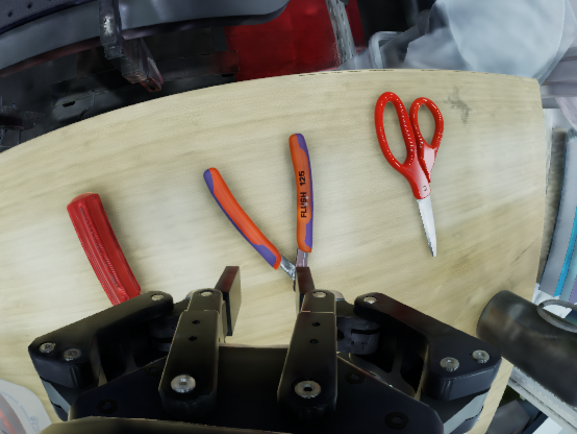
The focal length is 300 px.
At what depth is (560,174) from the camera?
36.6cm

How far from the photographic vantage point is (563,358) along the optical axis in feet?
0.628

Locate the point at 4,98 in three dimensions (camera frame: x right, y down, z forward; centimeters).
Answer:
(-102.2, -42.1, 65.3)

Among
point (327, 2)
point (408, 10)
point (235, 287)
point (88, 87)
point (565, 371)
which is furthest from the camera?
point (408, 10)

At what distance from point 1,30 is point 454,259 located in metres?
0.538

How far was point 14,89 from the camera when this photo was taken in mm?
659

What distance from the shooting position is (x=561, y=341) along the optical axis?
205mm

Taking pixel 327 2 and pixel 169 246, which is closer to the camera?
pixel 169 246

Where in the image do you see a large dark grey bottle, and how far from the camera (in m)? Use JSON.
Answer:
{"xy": [566, 362], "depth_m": 0.187}

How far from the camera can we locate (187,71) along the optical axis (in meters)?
0.756

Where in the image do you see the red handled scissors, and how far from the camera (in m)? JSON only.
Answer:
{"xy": [415, 154], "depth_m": 0.233}

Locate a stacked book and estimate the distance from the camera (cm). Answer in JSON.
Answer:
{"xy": [575, 291], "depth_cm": 36.3}

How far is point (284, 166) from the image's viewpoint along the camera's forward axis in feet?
0.712

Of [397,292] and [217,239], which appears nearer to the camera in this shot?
[217,239]

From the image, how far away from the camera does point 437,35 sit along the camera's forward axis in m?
0.427

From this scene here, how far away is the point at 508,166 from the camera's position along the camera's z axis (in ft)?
0.935

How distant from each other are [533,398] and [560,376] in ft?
1.311

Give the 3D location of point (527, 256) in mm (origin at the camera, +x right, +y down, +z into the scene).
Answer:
(351, 59, 335)

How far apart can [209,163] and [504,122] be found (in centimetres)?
32.5

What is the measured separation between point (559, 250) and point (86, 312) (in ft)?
2.201
